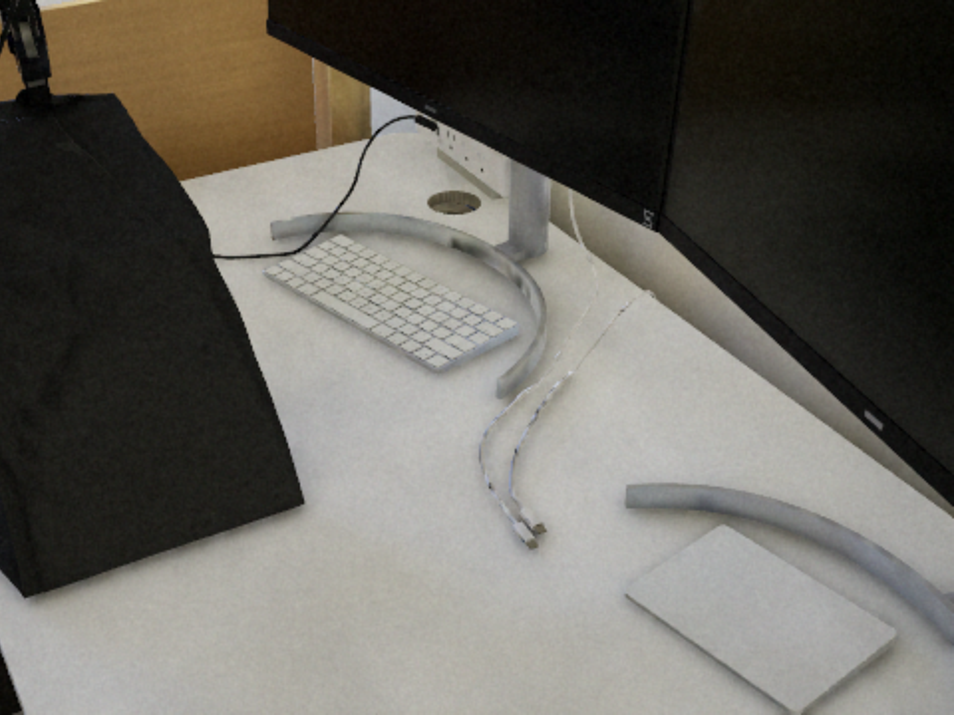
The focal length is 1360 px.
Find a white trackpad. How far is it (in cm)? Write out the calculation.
Location: (764, 646)
Edges: (676, 554), (849, 677)
Size in pixels = √((849 − 676)² + (677 − 554)²) = 212 px
Actual size ≈ 15.9 cm
Depth = focal length × actual size ÷ size in pixels = 1360 × 15.9 ÷ 212 = 102.0 cm
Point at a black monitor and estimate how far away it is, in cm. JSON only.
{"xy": [581, 78], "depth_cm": 115.2}
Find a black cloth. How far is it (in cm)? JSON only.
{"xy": [60, 386], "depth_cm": 111.0}
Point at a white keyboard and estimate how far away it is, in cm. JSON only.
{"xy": [440, 338], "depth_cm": 134.8}
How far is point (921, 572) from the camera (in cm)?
104.6
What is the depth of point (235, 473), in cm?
113.4
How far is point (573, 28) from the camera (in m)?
1.142
